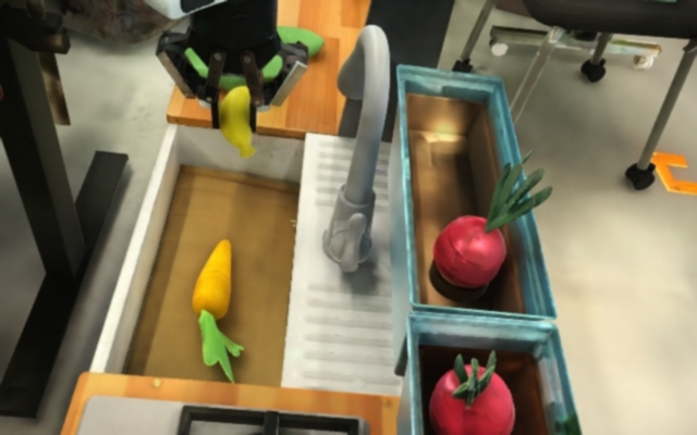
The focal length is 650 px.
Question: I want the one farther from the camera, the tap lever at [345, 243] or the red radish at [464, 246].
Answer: the tap lever

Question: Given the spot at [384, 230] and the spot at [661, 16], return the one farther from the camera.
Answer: the spot at [661, 16]

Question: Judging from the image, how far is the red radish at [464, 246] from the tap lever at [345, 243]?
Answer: around 14.6 centimetres

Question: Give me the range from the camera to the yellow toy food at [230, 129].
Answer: around 64.8 centimetres

